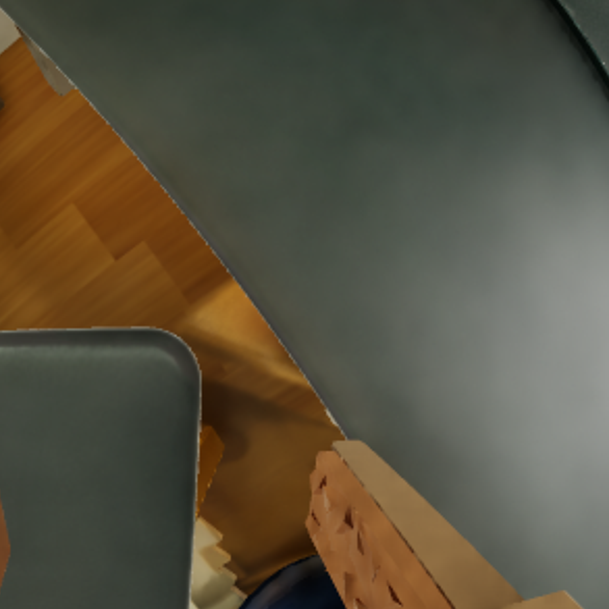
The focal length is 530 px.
(1) depth from camera for the point at (285, 601)
(Unit: millimetres) Number only.
Solution: 388
(2) The point at (466, 348) — depth, in millimetres? Number only.
Solution: 120
(3) Please report the distance between the lens and the point at (553, 53). (Unit: millimetres) Number only.
Solution: 117
(4) What's the range from the camera to the point at (483, 142), in millimetres? Number only.
Solution: 117
